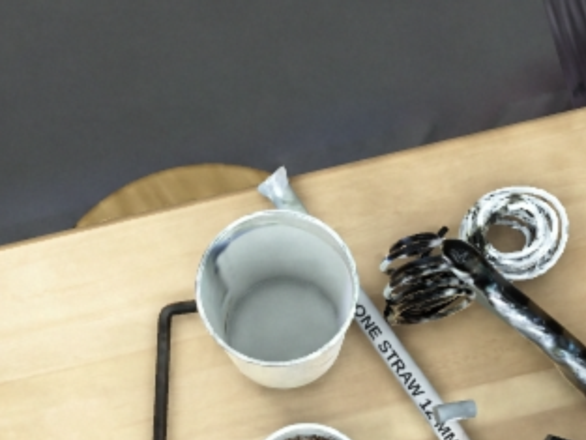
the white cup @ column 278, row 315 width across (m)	0.108
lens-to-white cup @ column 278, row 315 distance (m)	0.896
